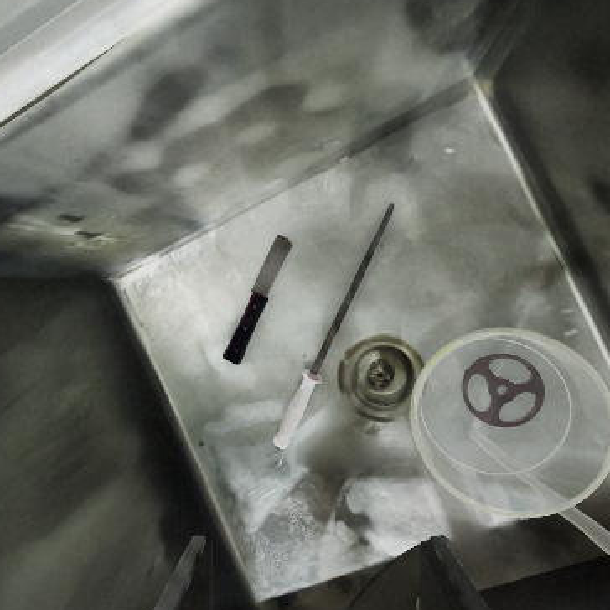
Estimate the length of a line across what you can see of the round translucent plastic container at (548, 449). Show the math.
Actual size: about 22.5 cm
Endpoints: (514, 328), (514, 517)
Apparent size = 517 - 328 = 189 px
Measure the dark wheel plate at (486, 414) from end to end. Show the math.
Actual size: about 10.0 cm
Endpoints: (474, 361), (531, 418)
Apparent size = sqrt((531 - 474)^2 + (418 - 361)^2) = 81 px
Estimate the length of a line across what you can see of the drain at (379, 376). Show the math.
Actual size: about 12.2 cm
Endpoints: (367, 413), (393, 335)
Apparent size = sqrt((393 - 367)^2 + (413 - 335)^2) = 82 px
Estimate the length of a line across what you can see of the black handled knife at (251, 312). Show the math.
Actual size: about 19.8 cm
Endpoints: (230, 361), (285, 238)
Apparent size = sqrt((285 - 230)^2 + (361 - 238)^2) = 135 px
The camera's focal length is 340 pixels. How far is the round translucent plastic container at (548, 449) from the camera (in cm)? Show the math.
Distance from the camera = focal length * actual size / apparent size = 340 * 22.5 / 189 = 40.5 cm
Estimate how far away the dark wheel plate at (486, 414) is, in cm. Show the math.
Distance from the camera = focal length * actual size / apparent size = 340 * 10.0 / 81 = 42.0 cm
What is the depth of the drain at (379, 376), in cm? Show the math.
Distance from the camera = focal length * actual size / apparent size = 340 * 12.2 / 82 = 50.6 cm
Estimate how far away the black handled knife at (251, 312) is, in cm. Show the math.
Distance from the camera = focal length * actual size / apparent size = 340 * 19.8 / 135 = 49.9 cm
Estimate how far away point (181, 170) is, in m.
0.338
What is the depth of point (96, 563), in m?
0.342
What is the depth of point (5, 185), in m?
0.250
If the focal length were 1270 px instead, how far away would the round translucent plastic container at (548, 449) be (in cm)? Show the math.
Distance from the camera = focal length * actual size / apparent size = 1270 * 22.5 / 189 = 151.2 cm
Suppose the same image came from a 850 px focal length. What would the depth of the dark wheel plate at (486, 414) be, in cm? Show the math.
Distance from the camera = focal length * actual size / apparent size = 850 * 10.0 / 81 = 104.9 cm
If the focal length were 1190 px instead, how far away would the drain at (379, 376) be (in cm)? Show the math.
Distance from the camera = focal length * actual size / apparent size = 1190 * 12.2 / 82 = 177.0 cm
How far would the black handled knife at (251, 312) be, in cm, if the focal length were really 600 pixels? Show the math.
Distance from the camera = focal length * actual size / apparent size = 600 * 19.8 / 135 = 88.0 cm
